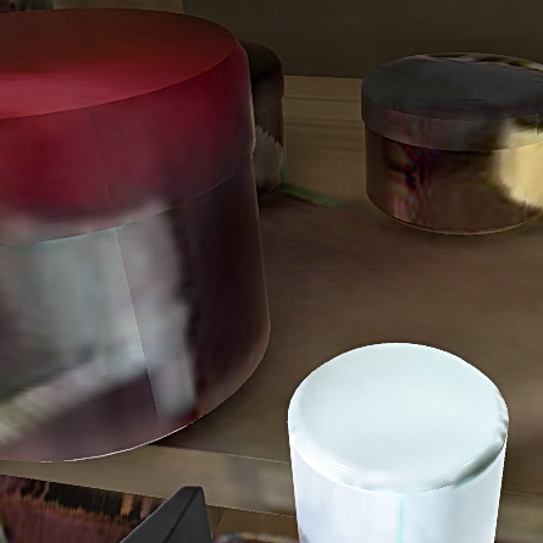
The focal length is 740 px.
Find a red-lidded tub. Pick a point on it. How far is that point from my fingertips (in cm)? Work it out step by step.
Where the fingertips would meet: at (389, 508), depth ≈ 11.4 cm
Red-lidded tub: at (132, 183), depth ≈ 11.1 cm
Ahead = object depth - fingertip depth = 11.1 - 11.4 = -0.3 cm
Right of the fingertips ≈ -3.9 cm
Down from the fingertips ≈ -4.9 cm
Distance = √(ahead² + right² + down²) = √((-0.3)² + (-3.9)² + (-4.9)²) = 6.3 cm
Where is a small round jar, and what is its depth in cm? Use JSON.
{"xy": [469, 132], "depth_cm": 19.1}
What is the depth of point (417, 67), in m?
0.22
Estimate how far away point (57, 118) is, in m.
0.10
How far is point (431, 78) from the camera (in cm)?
21.2
